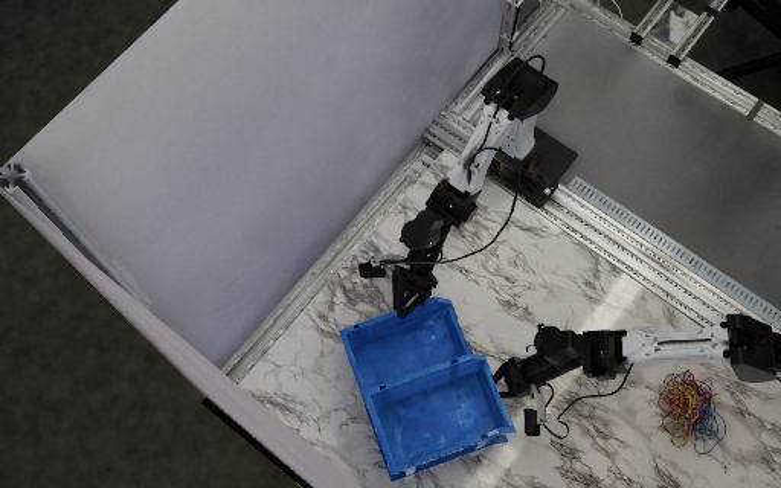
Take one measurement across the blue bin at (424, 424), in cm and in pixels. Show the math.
Real size ~ 15.3 cm
Opposite edges: (423, 369), (453, 452)
Apparent size = sqrt((453 - 423)**2 + (452 - 369)**2) = 88 px
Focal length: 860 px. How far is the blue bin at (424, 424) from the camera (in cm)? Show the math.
Distance = focal length * real size / apparent size = 860 * 15.3 / 88 = 149.5 cm
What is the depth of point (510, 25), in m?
1.954
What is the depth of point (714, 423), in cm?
170.6
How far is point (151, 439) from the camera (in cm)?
247.5
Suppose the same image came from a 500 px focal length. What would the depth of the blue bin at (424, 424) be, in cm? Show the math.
Distance = focal length * real size / apparent size = 500 * 15.3 / 88 = 86.9 cm
